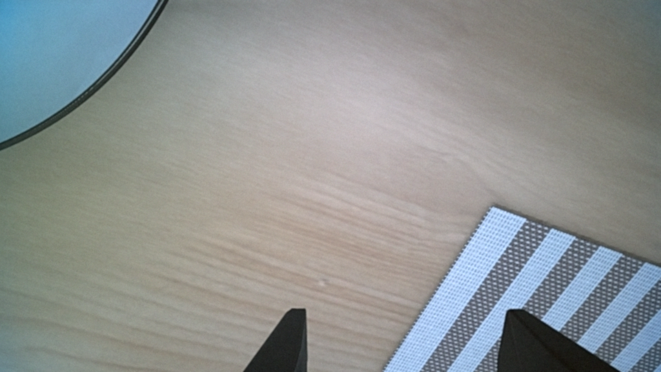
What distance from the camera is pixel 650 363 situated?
24.9 cm

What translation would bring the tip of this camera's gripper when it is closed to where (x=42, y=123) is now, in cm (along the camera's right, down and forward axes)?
(-7.6, -4.0, 2.2)

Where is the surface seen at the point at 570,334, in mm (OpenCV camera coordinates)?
(101, 62, 236)

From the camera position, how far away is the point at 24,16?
0.13 meters

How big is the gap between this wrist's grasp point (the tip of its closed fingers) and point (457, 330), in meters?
0.14

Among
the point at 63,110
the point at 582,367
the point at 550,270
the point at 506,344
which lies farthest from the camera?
the point at 550,270

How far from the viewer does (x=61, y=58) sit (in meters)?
0.13

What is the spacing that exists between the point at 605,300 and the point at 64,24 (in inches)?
8.51

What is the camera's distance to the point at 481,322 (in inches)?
9.00

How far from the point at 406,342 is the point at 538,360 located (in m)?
0.15

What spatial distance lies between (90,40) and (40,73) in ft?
0.05

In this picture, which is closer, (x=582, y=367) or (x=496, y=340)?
(x=582, y=367)

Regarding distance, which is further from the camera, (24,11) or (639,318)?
(639,318)

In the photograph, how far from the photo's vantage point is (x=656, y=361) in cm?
24.8

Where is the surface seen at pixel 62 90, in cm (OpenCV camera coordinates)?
(-6.0, -2.1, 12.5)

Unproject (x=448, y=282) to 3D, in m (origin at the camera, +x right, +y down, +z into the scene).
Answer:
(0.046, 0.037, 0.217)

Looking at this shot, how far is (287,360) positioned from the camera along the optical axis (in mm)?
74

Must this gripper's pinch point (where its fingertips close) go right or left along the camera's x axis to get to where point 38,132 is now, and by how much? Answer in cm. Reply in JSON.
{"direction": "left", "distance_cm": 7.7}

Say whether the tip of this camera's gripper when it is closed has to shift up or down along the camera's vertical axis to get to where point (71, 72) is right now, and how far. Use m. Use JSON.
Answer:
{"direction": "up", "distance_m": 0.052}

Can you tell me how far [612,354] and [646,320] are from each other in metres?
0.02

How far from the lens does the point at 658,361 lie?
0.25m

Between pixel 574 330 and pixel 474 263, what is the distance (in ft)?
0.20

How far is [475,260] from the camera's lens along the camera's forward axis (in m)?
0.21

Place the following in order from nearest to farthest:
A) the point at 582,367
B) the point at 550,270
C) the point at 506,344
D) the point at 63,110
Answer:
the point at 582,367 → the point at 506,344 → the point at 63,110 → the point at 550,270

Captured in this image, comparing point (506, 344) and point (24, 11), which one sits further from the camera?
point (24, 11)

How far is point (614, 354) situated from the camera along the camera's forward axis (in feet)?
0.80
